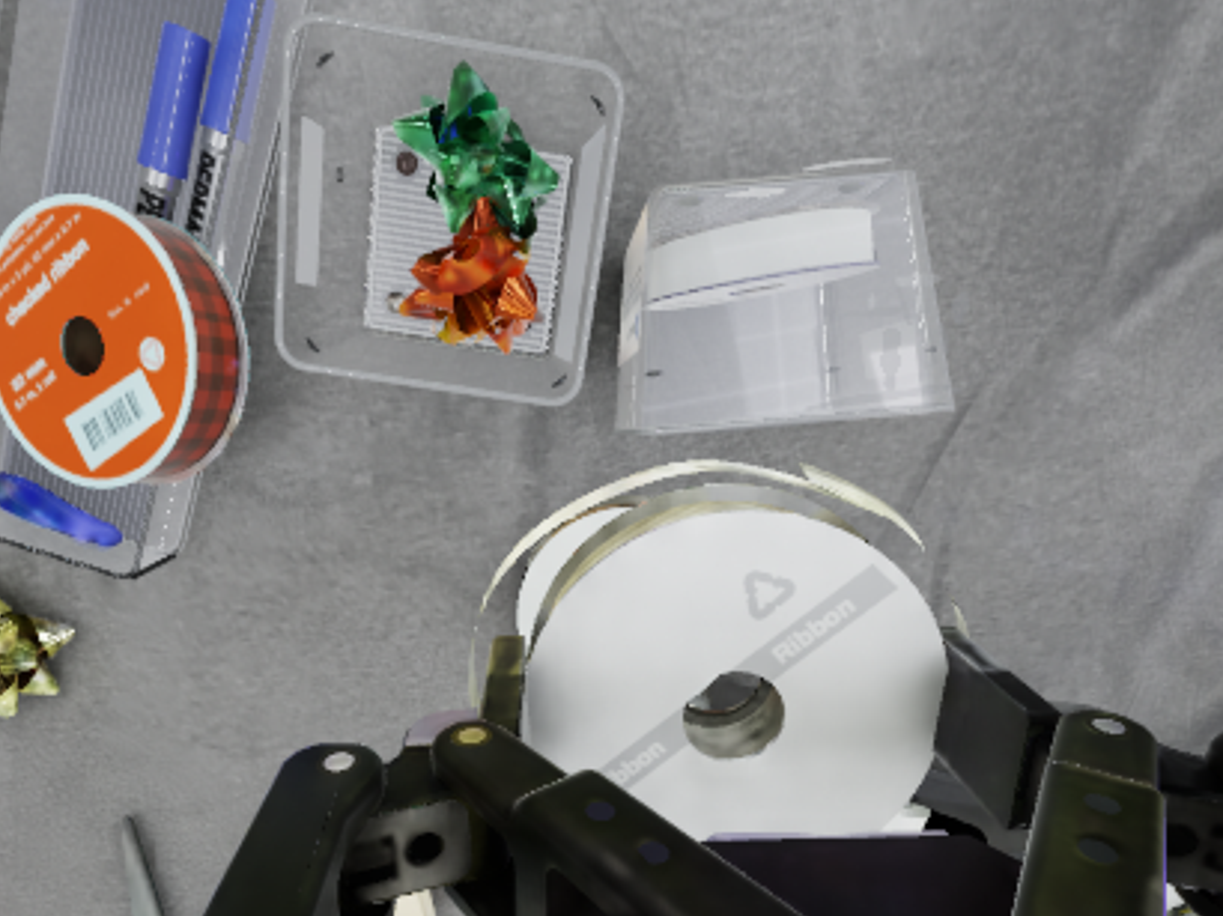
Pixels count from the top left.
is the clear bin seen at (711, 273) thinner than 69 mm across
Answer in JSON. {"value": false}
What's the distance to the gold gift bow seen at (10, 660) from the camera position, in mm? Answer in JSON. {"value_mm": 337}
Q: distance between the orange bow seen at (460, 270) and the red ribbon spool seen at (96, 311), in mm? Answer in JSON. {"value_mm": 126}
